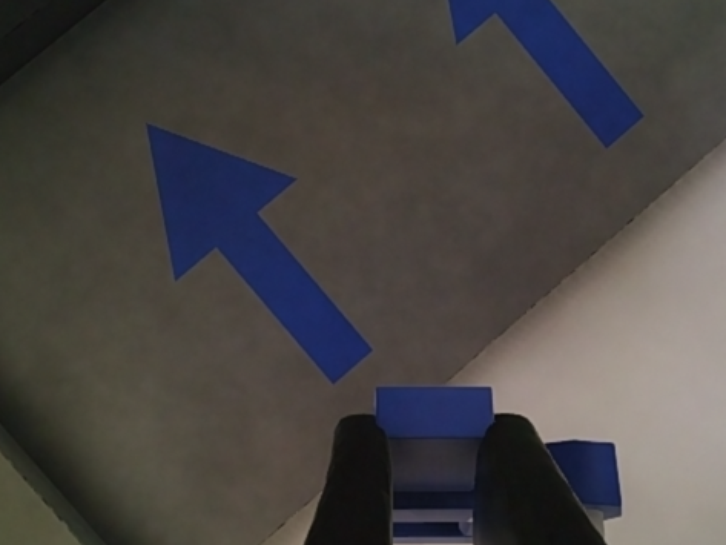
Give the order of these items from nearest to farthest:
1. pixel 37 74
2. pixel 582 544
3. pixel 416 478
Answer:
pixel 582 544 → pixel 416 478 → pixel 37 74

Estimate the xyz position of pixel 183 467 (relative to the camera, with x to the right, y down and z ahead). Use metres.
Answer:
(-0.033, 0.036, 0.198)

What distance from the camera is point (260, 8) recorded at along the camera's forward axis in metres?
0.20

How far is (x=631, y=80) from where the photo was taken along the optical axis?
210mm

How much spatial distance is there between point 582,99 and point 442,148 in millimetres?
29

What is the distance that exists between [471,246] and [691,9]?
0.210 ft

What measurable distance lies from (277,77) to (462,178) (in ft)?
0.13

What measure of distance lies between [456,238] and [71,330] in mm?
74

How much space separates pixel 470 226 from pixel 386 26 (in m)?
0.04

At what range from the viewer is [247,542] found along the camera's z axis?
0.653ft

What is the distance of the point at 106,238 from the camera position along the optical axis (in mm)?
196

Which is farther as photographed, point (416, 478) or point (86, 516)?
point (86, 516)

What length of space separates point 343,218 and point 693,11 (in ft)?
0.26

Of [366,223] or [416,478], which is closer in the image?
[416,478]

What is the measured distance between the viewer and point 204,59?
0.653ft

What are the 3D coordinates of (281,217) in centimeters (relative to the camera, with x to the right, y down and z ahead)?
(-1.5, -1.0, 20.1)

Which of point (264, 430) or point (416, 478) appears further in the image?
point (264, 430)

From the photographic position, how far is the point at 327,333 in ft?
0.66

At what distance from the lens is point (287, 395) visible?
200mm

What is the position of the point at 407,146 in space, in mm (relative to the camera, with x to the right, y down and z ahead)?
(8, -24, 204)

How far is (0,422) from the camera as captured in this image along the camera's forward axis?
194 mm

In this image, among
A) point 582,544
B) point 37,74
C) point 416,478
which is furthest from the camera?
point 37,74

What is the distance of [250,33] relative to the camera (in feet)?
0.66
